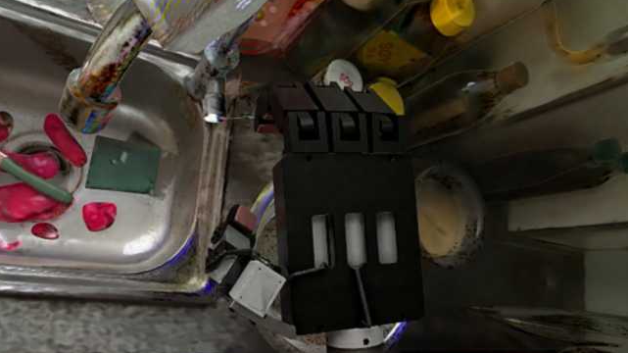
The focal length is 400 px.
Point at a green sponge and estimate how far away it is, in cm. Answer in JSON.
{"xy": [113, 156], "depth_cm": 65.2}
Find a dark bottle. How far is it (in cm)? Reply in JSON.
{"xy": [520, 165], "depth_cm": 63.8}
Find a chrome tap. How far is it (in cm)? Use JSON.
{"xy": [125, 38], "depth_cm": 20.6}
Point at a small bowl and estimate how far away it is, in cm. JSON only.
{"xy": [446, 176], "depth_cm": 72.1}
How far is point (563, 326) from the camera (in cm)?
69.4
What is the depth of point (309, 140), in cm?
29.4
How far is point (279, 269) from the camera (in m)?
0.293
